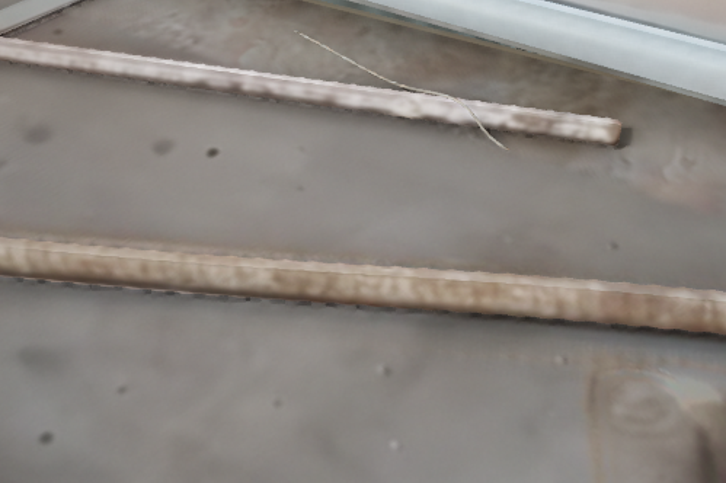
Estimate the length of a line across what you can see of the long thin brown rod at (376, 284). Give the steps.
Real size ≈ 1.8 cm
Edges: (375, 306), (378, 266)
Size in the image = √((378 − 375)² + (306 − 266)²) = 40 px
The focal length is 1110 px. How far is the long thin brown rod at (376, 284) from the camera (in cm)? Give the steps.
Distance from the camera = focal length × real size / size in the image = 1110 × 1.8 / 40 = 50.0 cm
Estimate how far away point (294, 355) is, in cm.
48.5
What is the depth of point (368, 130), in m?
0.58
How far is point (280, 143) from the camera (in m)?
0.58
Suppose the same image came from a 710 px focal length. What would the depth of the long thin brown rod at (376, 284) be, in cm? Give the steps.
Distance from the camera = focal length × real size / size in the image = 710 × 1.8 / 40 = 31.9 cm
